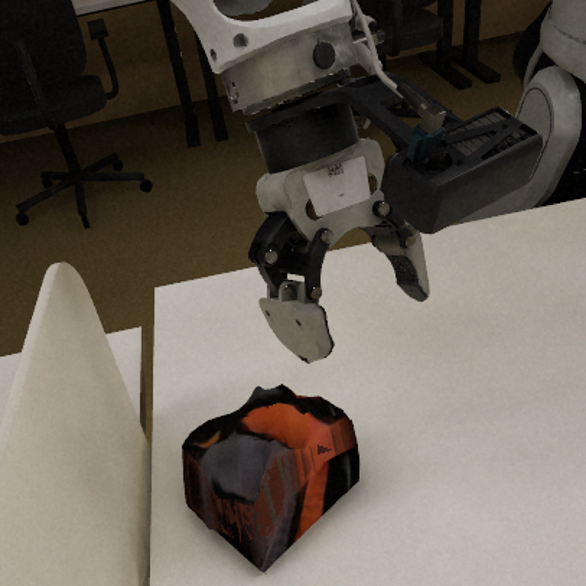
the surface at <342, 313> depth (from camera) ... 685 millimetres
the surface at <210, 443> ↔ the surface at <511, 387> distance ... 284 millimetres
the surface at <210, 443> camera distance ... 468 millimetres
